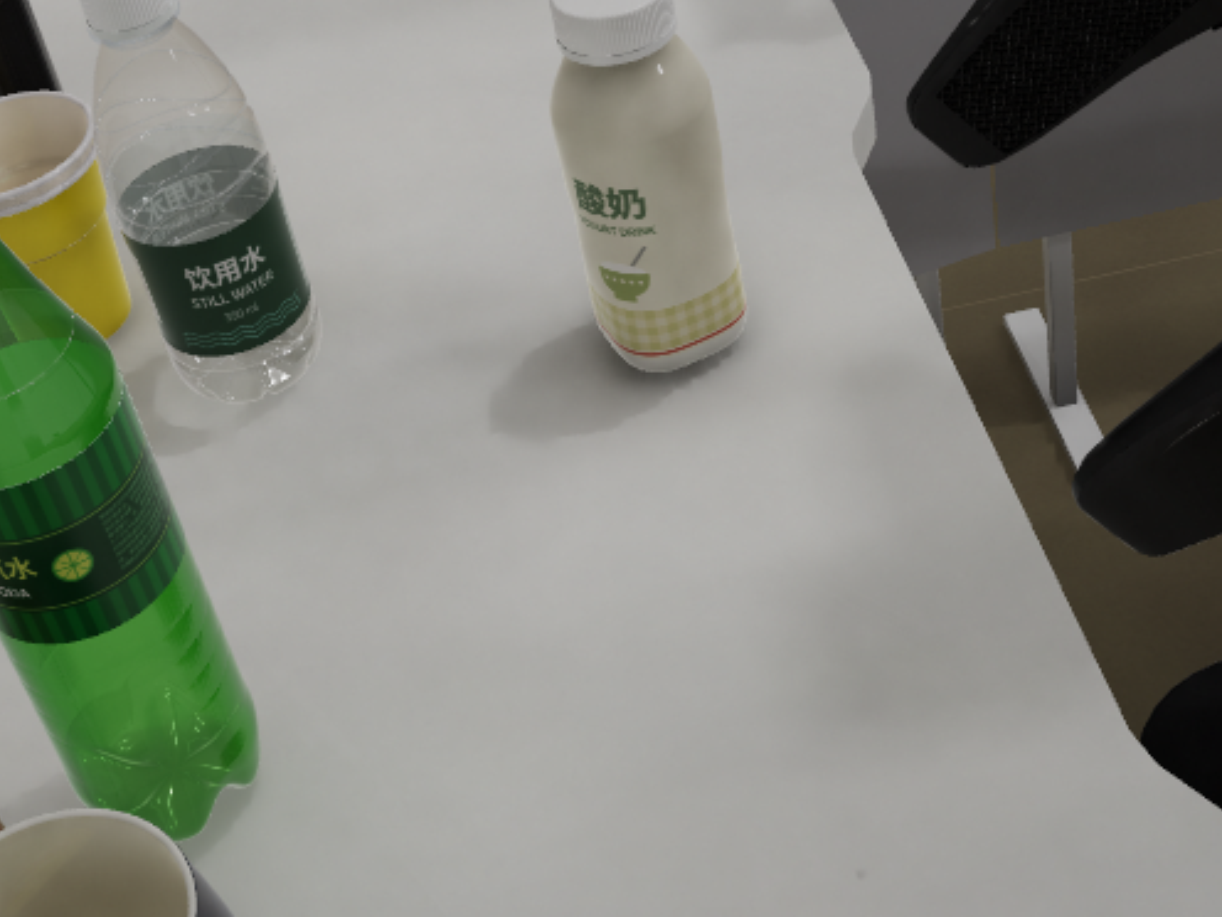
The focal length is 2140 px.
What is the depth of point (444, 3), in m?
1.013
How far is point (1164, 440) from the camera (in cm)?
31.4
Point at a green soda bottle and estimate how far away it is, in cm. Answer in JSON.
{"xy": [139, 669], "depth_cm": 60.5}
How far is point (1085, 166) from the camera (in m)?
1.598
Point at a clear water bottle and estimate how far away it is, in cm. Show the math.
Position in the image: (158, 173)
Edges: (120, 228), (275, 176)
Span in pixels = √((275 − 120)² + (228 − 176)²) = 163 px
Actual span ≈ 5.9 cm
Depth = focal length × actual span / span in pixels = 2140 × 5.9 / 163 = 77.5 cm
